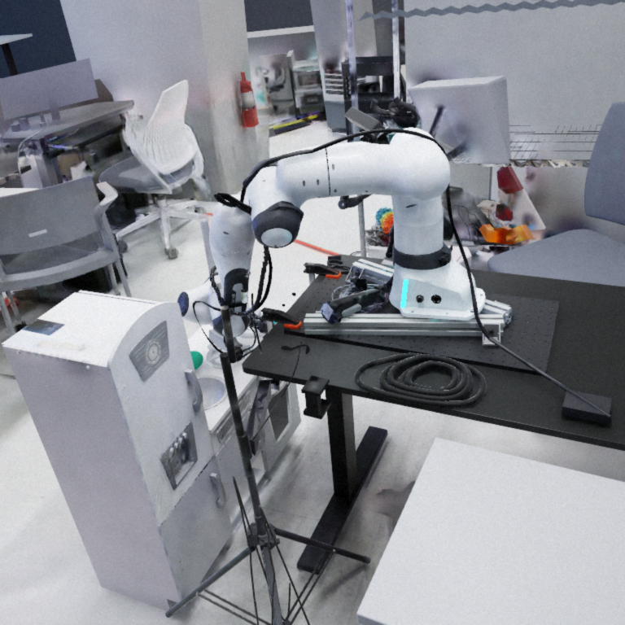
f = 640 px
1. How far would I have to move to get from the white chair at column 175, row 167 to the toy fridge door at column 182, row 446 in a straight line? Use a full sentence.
Going straight from the white chair at column 175, row 167 to the toy fridge door at column 182, row 446 covers 2.31 m.
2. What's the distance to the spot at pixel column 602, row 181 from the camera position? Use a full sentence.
The spot at pixel column 602, row 181 sits 2.27 m from the camera.
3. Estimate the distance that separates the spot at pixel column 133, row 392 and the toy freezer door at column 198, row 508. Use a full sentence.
The segment joining the spot at pixel column 133, row 392 and the toy freezer door at column 198, row 508 has a length of 0.47 m.
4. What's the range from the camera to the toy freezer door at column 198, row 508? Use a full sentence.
The estimated depth of the toy freezer door at column 198, row 508 from the camera is 1.68 m.
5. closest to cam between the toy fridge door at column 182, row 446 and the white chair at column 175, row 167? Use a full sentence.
In the depth comparison of the toy fridge door at column 182, row 446 and the white chair at column 175, row 167, the closer one is the toy fridge door.
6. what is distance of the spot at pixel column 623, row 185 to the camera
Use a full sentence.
The spot at pixel column 623, row 185 lies at roughly 2.21 m from the camera.
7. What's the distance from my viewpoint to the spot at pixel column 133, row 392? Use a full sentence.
Seen from the camera, the spot at pixel column 133, row 392 lies at a depth of 1.37 m.
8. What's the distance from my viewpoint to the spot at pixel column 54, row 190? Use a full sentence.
From the viewpoint of this photo, the spot at pixel column 54, row 190 is 2.47 m away.
